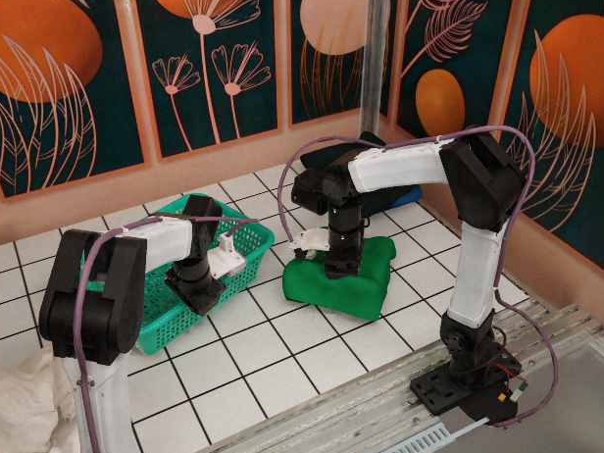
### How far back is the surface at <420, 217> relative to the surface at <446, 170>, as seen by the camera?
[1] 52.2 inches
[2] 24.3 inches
2

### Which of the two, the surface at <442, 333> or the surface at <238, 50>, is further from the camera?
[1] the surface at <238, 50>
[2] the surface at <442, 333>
1

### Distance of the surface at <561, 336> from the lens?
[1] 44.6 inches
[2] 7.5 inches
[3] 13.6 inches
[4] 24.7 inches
1

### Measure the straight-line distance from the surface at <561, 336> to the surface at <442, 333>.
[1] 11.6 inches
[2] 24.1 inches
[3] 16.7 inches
1

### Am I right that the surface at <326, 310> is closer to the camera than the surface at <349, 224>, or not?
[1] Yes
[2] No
2

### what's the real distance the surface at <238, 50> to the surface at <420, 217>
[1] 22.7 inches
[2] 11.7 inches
1

